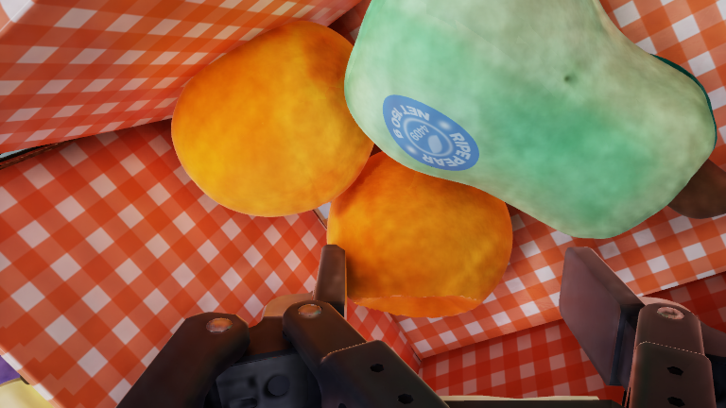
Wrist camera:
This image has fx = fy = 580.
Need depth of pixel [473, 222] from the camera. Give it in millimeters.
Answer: Somewhere near 156 mm.
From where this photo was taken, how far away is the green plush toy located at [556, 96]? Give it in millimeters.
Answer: It's roughly 111 mm from the lens.
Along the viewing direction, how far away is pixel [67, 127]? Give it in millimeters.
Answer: It's about 133 mm away.
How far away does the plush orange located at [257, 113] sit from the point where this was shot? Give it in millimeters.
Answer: About 136 mm from the camera.
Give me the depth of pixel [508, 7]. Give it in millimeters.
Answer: Estimated at 104 mm.
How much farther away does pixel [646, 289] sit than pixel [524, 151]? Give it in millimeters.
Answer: About 63 mm.
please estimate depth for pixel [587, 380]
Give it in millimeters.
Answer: 175 mm, roughly.
